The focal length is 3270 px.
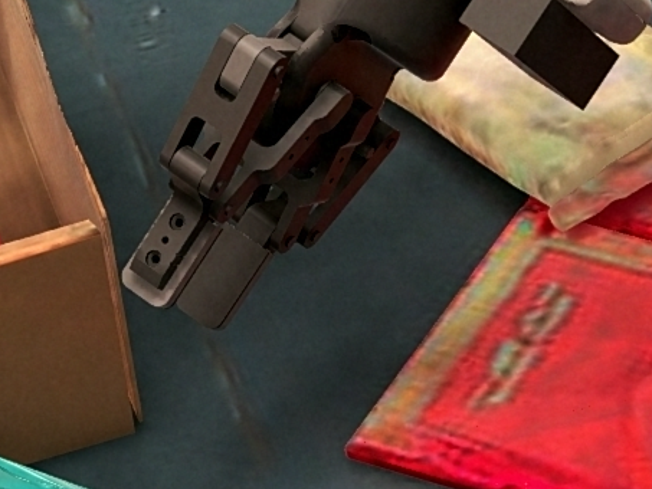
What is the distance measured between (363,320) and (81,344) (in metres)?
0.135

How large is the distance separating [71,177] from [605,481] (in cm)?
25.4

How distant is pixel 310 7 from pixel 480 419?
0.201 metres

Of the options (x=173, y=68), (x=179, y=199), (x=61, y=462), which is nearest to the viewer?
(x=179, y=199)

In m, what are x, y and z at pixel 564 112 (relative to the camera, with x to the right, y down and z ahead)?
(0.102, -0.056, 1.394)

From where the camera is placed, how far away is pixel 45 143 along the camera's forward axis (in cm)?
140.9

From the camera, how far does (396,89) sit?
57.03 inches

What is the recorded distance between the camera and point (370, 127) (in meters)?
1.235

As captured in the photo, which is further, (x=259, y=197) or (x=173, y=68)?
(x=173, y=68)

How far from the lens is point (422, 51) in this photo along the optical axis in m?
1.197

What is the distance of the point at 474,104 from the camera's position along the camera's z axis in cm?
141.2

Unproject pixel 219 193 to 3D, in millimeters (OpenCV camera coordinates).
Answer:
(-38, -18, 1177)

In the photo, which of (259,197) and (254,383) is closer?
(259,197)

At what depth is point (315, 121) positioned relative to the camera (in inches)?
47.22

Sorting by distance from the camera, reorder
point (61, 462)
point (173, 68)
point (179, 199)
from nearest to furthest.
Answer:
point (179, 199)
point (61, 462)
point (173, 68)

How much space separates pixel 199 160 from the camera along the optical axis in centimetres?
117.7

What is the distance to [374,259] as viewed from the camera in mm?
1388

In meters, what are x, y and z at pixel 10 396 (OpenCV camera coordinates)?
(-0.125, 0.060, 1.293)

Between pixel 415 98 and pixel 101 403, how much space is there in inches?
8.74

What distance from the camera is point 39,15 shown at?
1.550 m

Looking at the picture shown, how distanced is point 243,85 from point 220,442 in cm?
20.6

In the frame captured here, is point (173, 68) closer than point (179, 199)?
No

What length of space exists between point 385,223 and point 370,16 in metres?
0.231
